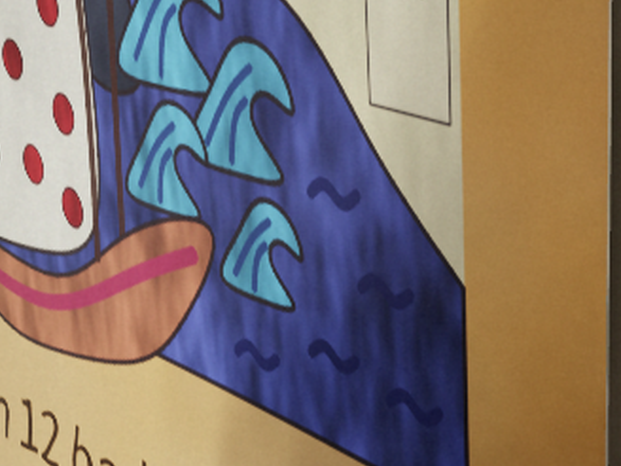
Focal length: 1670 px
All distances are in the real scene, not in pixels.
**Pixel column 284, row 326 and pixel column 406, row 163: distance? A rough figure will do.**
0.02 m

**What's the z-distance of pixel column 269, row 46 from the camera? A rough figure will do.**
0.13 m

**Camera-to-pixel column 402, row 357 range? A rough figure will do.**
0.12 m

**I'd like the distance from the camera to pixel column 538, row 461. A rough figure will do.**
0.11 m

